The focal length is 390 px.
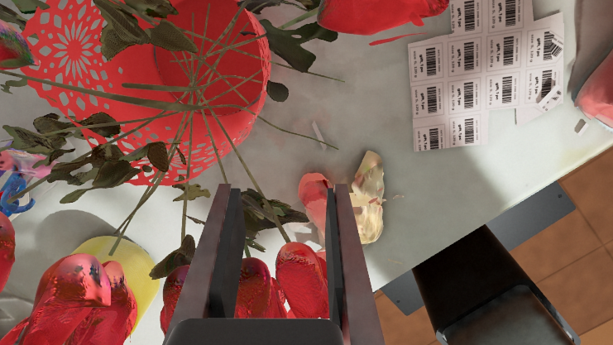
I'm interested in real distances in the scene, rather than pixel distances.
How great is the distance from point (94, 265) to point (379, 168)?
304mm

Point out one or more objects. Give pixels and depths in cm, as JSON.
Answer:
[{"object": "red rose", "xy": [61, 300], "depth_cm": 20.2}, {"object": "white barcode label sheet", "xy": [468, 87], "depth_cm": 41.0}]

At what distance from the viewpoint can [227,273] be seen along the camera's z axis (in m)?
0.107

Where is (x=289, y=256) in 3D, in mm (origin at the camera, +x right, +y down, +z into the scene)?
(-10, 47, 217)

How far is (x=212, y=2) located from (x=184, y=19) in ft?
0.110

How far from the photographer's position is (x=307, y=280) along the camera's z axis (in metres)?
0.210

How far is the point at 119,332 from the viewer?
230mm

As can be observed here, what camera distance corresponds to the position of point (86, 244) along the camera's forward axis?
477 millimetres

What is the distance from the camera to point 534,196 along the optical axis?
1017mm

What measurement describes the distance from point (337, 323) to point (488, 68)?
37.7 centimetres

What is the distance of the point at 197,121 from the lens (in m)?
0.405

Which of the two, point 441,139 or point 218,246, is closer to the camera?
point 218,246

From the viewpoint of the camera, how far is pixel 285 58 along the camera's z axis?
228mm

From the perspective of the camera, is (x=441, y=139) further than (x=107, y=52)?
Yes

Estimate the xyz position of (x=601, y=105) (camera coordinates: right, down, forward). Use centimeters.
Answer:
(29.6, -6.7, 39.6)

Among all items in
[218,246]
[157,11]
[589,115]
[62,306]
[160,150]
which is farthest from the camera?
[589,115]

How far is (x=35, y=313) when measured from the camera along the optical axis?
19.8cm

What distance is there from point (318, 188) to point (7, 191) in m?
0.292
